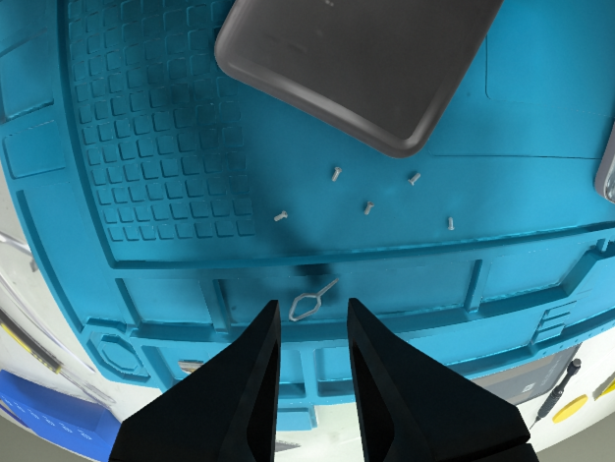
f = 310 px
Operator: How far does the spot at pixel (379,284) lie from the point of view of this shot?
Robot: 12.0 cm, roughly.
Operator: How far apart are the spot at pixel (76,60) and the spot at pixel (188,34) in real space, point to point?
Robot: Looks like 4.5 cm.
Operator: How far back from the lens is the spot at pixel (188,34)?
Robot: It's 7.6 cm away.
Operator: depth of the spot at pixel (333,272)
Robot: The spot at pixel (333,272) sits about 11.1 cm away.
